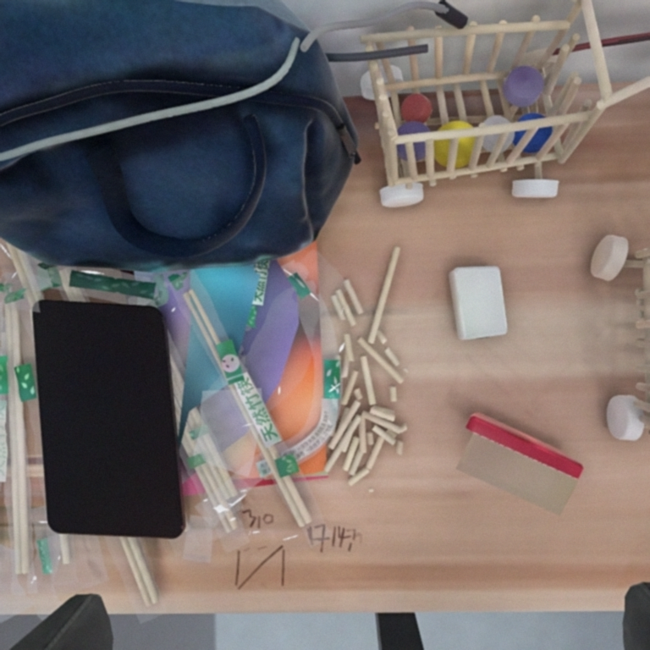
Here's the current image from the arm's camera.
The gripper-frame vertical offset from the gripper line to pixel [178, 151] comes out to 0.05 metres up.
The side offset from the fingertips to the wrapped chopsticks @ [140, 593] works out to 0.15 metres to the left.
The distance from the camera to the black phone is 0.38 metres.
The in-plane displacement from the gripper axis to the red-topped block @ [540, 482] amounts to 0.14 metres to the right and 0.16 metres down.
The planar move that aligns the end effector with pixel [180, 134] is 0.09 metres to the left and 0.06 metres up.
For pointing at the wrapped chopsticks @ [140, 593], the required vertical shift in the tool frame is down.
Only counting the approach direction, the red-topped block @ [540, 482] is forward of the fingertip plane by 0.21 metres.
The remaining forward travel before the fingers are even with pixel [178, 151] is 0.22 metres.
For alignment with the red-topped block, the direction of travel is right.
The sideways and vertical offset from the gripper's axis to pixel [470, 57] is 0.08 metres to the right and 0.10 metres up.
